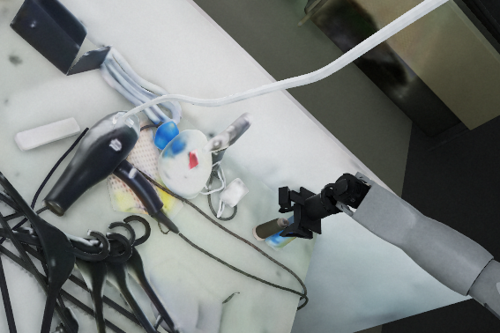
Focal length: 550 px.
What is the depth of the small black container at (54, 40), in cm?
121.0
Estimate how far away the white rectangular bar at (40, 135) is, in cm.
111.7
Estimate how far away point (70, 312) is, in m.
1.005
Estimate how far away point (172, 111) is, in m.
1.362
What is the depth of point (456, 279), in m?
1.057
